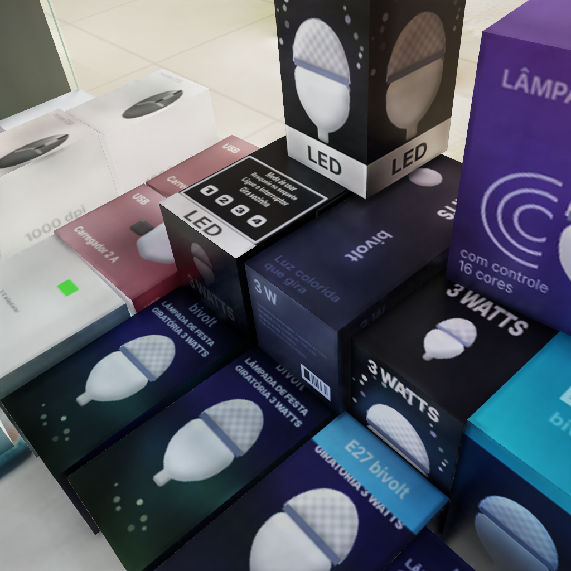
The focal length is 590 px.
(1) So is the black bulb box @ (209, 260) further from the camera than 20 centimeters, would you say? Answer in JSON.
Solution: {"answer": true}
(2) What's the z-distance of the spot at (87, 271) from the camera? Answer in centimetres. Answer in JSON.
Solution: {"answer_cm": 41.7}
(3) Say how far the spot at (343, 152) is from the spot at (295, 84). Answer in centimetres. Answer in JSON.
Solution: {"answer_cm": 4.9}
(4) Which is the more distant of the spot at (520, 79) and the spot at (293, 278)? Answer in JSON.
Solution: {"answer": "spot at (293, 278)"}
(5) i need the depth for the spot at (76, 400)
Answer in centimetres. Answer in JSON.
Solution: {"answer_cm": 34.9}
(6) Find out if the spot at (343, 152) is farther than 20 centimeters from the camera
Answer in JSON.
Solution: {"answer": true}
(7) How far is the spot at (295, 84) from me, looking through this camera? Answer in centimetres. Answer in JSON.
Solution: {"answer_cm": 34.4}
